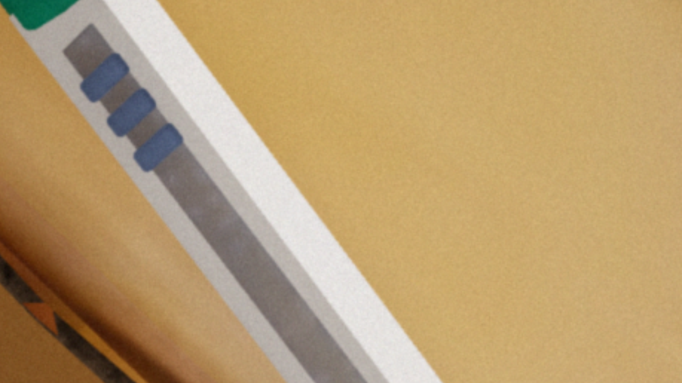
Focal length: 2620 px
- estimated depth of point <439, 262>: 44 cm.
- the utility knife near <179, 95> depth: 41 cm.
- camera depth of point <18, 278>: 42 cm.
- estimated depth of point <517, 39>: 46 cm.
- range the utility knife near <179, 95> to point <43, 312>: 4 cm.
